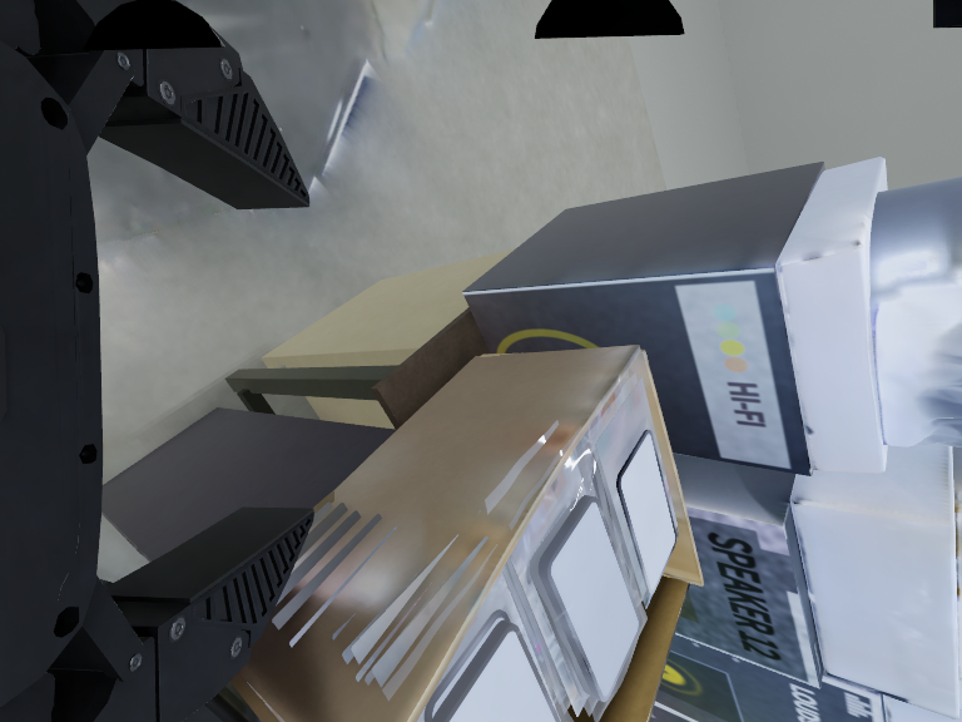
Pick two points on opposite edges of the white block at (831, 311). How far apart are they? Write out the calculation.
Real size ≈ 32.8 cm
Opposite edges: (831, 167), (831, 470)
Size in pixels = 470 - 167 = 303 px
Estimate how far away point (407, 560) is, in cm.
32.6
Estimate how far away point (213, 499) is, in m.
0.616
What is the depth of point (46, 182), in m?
0.064
